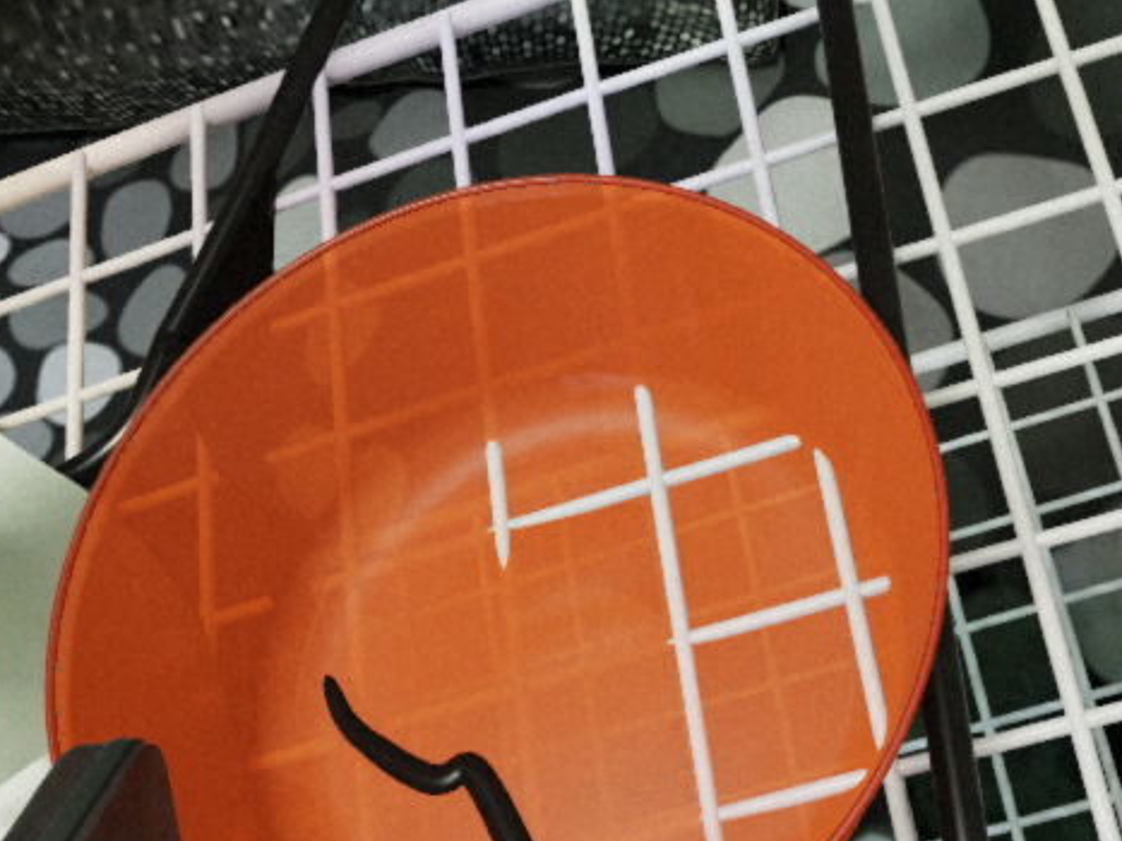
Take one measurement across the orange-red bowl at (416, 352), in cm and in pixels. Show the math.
True size ≈ 12.0 cm
Edge pixels: (55, 595), (946, 595)
Size in pixels = 946 − 55 = 891 px
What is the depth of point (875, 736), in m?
0.223
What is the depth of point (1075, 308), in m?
0.453
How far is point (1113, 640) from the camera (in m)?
0.568
